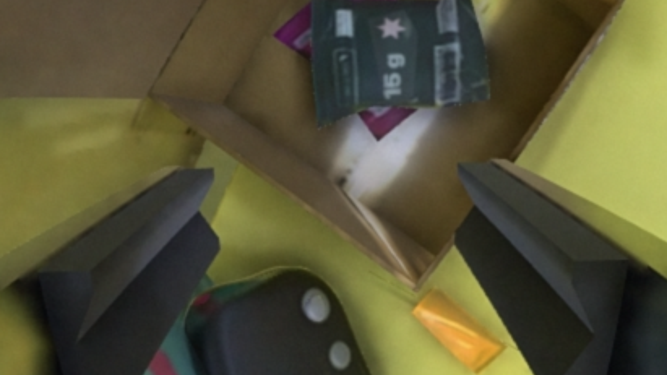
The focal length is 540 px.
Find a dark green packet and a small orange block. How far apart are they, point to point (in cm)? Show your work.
Dark green packet: pixel (348, 67), depth ~ 18.0 cm
Small orange block: pixel (435, 302), depth ~ 20.5 cm
Gap across the image ~ 9.0 cm
Depth gap = 20.5 - 18.0 = 2.5 cm
Straight-line distance = sqrt(gap across the image**2 + depth gap**2) = sqrt(9.0**2 + 2.5**2) = 9.3 cm
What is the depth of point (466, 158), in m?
0.191
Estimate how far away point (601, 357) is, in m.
0.064
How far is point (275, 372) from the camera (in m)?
0.186
